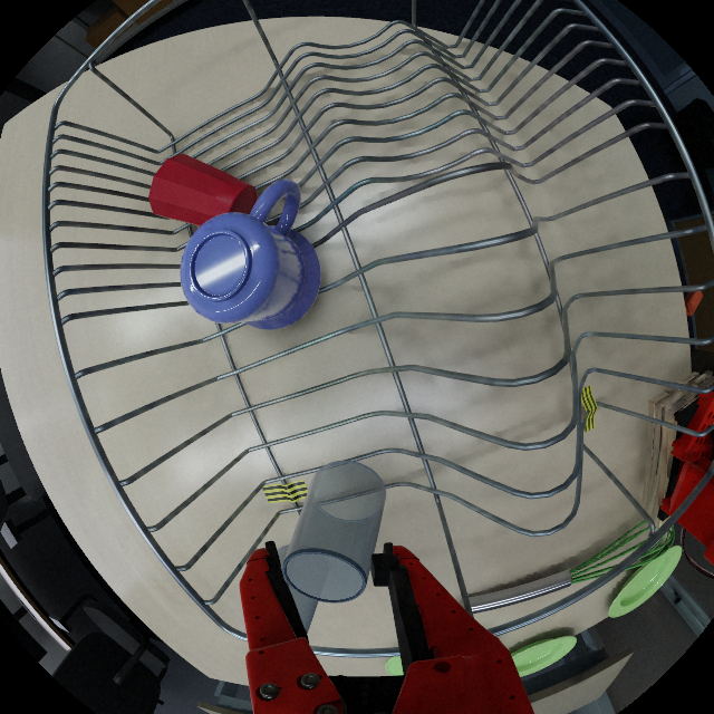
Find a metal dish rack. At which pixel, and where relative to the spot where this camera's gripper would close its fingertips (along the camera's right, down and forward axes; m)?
(556, 368), offset (0.080, -0.081, -0.026)

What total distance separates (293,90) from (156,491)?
1.090 feet

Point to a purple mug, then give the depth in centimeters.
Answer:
(238, 287), 10.8 centimeters

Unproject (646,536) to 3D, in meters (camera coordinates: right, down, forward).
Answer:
(0.317, 0.196, 0.182)

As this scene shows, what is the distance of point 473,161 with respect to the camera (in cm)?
15.0

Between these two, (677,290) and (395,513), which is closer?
(677,290)

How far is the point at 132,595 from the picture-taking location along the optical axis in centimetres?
25.5

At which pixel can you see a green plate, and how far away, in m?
[530, 653], 0.217 m

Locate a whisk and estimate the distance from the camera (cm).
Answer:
(528, 588), 18.1 cm

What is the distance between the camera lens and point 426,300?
6.57 inches

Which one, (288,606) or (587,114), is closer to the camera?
(288,606)

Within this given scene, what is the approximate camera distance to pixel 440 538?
19.2 cm

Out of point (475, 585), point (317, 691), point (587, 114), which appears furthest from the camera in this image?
point (475, 585)

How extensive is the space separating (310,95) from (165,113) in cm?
12.7

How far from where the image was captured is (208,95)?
0.152m

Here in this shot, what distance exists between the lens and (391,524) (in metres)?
0.192

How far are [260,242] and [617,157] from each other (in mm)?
262

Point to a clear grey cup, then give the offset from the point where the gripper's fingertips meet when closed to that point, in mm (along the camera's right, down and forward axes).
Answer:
(331,514), offset (-2, -17, 1)

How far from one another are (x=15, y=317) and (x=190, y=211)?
1.118ft

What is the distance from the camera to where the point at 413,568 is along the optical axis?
0.097 meters

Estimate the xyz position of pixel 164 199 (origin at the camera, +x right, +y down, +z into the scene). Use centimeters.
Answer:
(-10.5, -8.6, 12.8)

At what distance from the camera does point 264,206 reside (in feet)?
0.365
